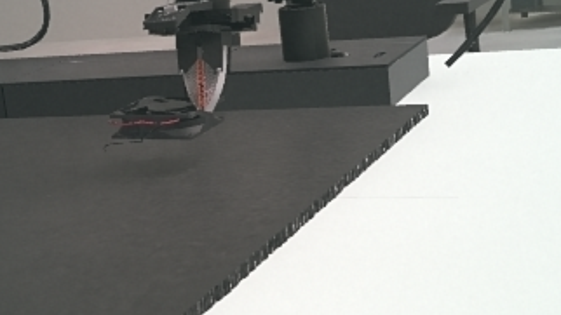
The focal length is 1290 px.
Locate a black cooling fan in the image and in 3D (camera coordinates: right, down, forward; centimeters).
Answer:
(148,117), at (-13.1, -4.0, 128.3)

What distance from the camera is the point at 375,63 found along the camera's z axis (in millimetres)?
1583

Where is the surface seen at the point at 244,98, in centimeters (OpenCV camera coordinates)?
(-4.5, -7.5, 164.5)

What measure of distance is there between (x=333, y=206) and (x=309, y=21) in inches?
20.53

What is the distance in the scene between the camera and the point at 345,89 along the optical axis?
1.59 m

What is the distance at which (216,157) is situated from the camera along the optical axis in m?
1.36

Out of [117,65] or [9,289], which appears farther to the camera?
[117,65]

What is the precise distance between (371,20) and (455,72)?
1.47m

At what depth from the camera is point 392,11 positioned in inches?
126.38

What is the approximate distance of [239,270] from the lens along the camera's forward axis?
98.7cm

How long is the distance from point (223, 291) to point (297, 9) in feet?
2.45

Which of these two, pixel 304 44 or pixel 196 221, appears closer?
pixel 196 221

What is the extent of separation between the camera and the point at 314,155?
1321 mm

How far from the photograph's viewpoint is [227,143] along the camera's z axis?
1.42 m

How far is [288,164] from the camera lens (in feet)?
4.25

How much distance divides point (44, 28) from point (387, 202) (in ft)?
3.03

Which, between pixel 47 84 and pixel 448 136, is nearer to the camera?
pixel 448 136

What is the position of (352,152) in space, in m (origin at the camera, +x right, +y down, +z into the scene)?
(0.073, -0.005, 1.318)
